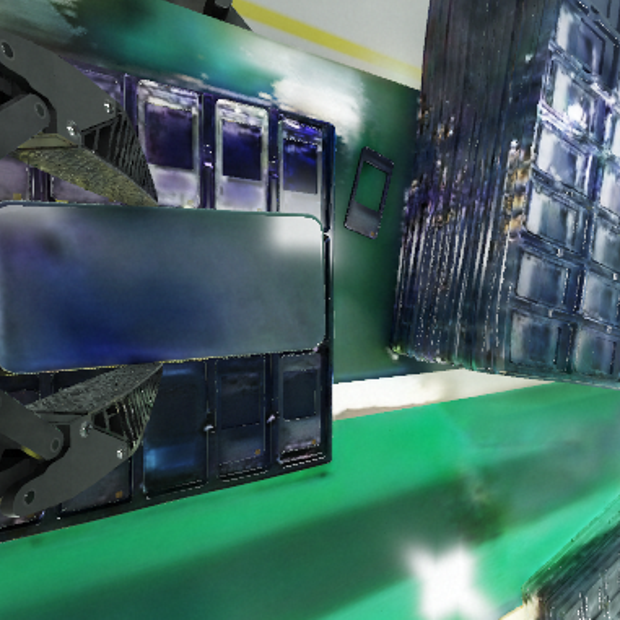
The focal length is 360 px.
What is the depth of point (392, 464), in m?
0.512
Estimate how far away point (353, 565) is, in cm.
49.0
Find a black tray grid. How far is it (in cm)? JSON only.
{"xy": [189, 422], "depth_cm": 35.1}
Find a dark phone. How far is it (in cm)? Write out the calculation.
Position in the image: (49, 313)
Endpoints: (154, 206), (157, 362)
Size in pixels = √((157 - 154)² + (362 - 206)²) = 156 px
True size ≈ 7.7 cm
Depth = focal length · true size / size in pixels = 360 · 7.7 / 156 = 17.8 cm
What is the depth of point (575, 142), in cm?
39.7
